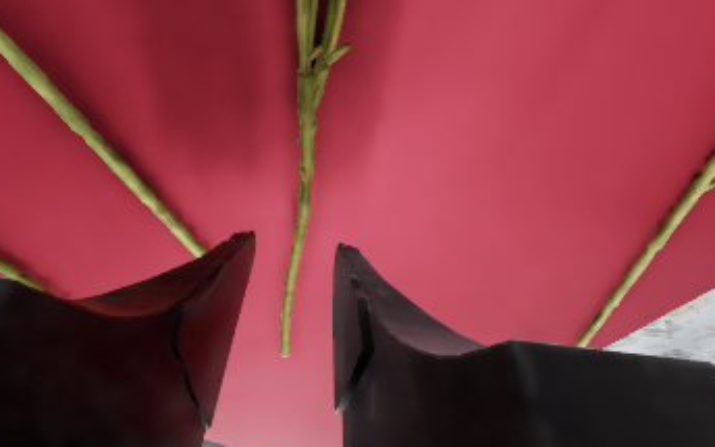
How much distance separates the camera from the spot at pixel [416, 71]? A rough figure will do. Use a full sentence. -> From where the picture was taken, the spot at pixel [416, 71] is about 6 inches away.
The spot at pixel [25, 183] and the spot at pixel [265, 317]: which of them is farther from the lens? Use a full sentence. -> As for the spot at pixel [25, 183] and the spot at pixel [265, 317], the farther away is the spot at pixel [265, 317].
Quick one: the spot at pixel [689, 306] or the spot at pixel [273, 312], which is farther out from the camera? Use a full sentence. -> When the spot at pixel [273, 312] and the spot at pixel [689, 306] are compared by camera distance, the farther is the spot at pixel [689, 306].
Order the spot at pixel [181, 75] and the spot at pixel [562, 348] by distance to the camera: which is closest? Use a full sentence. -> Between the spot at pixel [181, 75] and the spot at pixel [562, 348], the one more in the foreground is the spot at pixel [562, 348].
